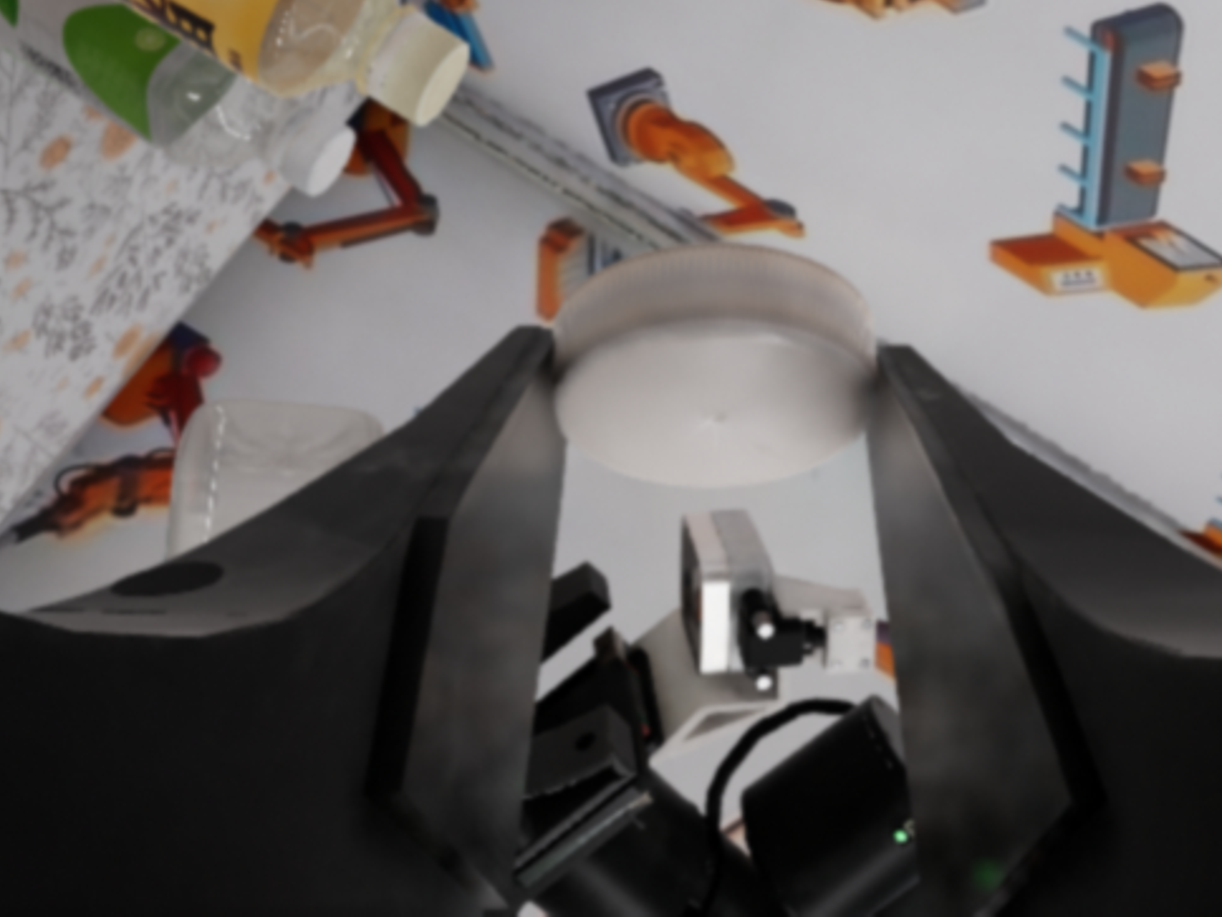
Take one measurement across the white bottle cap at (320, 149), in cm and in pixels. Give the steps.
Real span ≈ 3.2 cm
Edges: (295, 188), (340, 121)
Span in the image = √((340 − 295)² + (188 − 121)²) = 81 px
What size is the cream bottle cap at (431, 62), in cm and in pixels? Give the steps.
Real span ≈ 3.0 cm
Edges: (398, 113), (451, 33)
Span in the image = √((451 − 398)² + (113 − 33)²) = 96 px
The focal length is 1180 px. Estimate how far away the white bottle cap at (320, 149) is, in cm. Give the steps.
Depth = focal length × real span ÷ span in the image = 1180 × 3.2 ÷ 81 = 46.6 cm
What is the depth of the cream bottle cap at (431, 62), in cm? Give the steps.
Depth = focal length × real span ÷ span in the image = 1180 × 3.0 ÷ 96 = 36.9 cm
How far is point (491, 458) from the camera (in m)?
0.106
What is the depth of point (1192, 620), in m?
0.069
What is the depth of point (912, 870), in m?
0.386
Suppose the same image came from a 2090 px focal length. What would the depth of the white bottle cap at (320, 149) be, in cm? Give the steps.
Depth = focal length × real span ÷ span in the image = 2090 × 3.2 ÷ 81 = 82.6 cm
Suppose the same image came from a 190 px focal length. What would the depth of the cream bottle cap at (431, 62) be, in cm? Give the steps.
Depth = focal length × real span ÷ span in the image = 190 × 3.0 ÷ 96 = 5.9 cm
